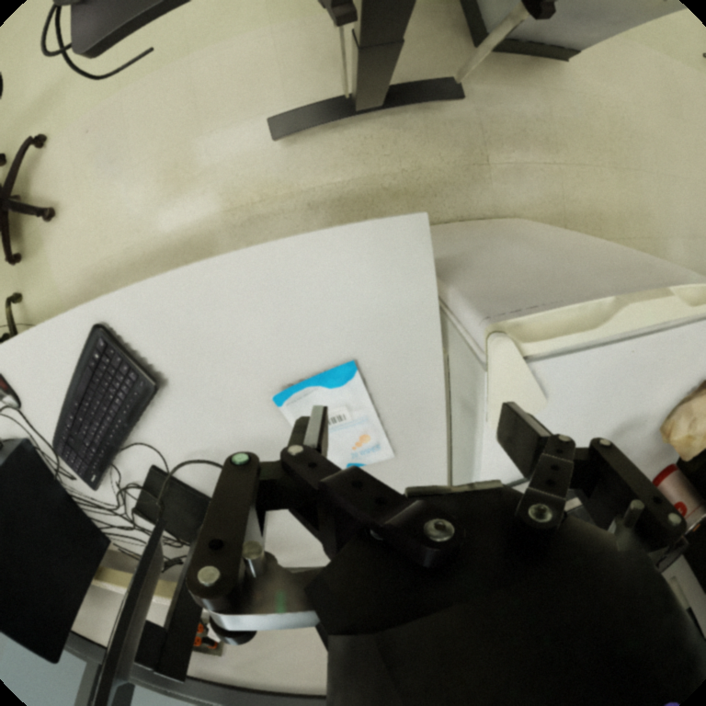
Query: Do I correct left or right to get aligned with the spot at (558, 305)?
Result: right
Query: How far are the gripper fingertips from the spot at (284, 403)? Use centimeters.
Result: 33.6 centimeters
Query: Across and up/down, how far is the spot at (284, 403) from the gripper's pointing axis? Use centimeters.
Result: left 12.9 centimeters / down 12.7 centimeters
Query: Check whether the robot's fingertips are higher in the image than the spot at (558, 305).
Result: no
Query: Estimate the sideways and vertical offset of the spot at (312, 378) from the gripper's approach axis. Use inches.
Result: left 3.4 inches / down 3.4 inches
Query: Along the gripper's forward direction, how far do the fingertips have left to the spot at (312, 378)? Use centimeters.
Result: 28.1 centimeters
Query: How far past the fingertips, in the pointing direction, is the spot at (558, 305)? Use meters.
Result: 0.161 meters
